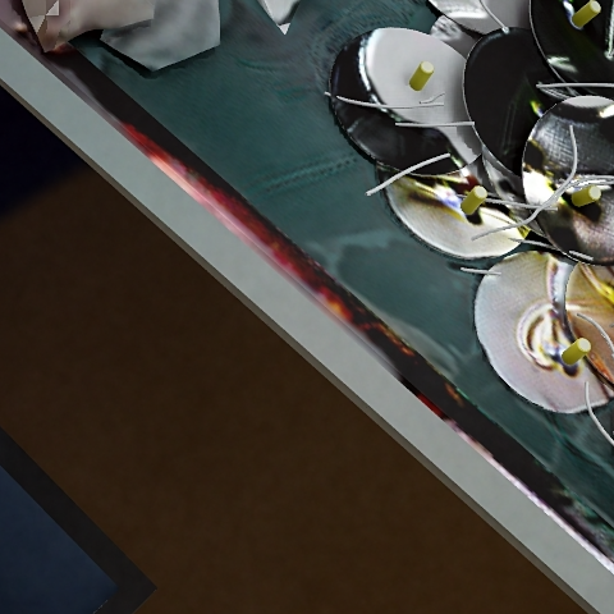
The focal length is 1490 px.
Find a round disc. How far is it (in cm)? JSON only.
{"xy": [512, 316], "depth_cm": 64.9}
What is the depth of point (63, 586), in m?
1.065
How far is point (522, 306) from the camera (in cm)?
65.3
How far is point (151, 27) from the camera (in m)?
0.633
